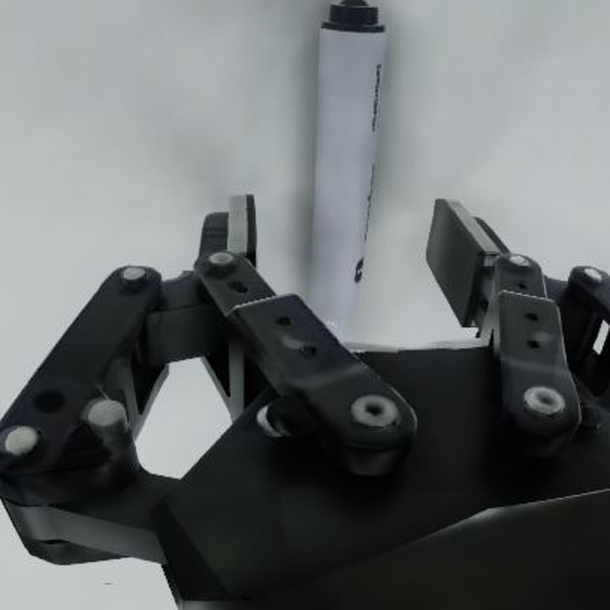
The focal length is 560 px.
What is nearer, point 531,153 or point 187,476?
point 187,476

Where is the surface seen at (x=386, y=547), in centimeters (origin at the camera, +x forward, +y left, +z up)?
(6.5, -1.1, -3.0)

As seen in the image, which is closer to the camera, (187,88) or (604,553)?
(604,553)

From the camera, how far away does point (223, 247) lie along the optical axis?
136mm

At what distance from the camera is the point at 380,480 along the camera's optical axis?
7.4 centimetres

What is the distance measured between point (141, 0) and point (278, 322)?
0.339 ft

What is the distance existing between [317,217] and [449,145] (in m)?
0.048

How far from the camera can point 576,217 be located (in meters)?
0.188

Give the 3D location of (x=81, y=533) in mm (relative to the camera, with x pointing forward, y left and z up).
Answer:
(75, 32, -35)

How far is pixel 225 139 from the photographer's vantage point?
0.527 ft

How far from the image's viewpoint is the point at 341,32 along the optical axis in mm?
131

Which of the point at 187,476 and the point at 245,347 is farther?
the point at 245,347

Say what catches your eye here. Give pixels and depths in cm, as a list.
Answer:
- white marker (349,103): 14.1 cm

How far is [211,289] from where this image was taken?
0.109 meters

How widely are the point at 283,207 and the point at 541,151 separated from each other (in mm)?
89

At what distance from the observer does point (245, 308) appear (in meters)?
0.097

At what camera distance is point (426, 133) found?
16.6 centimetres

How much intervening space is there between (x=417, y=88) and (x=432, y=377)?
0.327 ft
